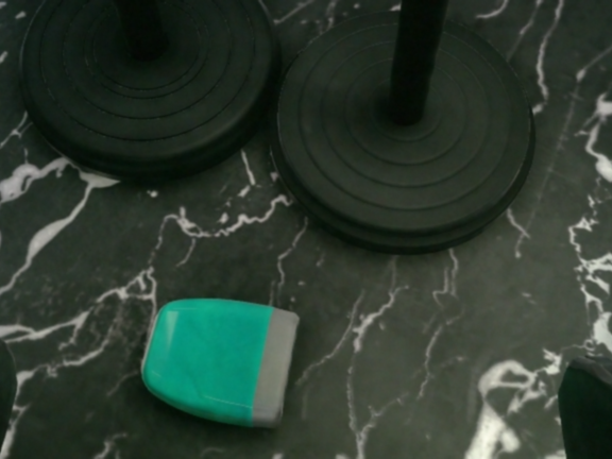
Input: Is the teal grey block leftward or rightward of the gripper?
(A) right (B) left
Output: B
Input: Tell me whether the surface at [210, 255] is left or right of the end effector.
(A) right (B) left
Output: B
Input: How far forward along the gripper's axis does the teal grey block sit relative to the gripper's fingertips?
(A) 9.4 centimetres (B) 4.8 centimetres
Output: A
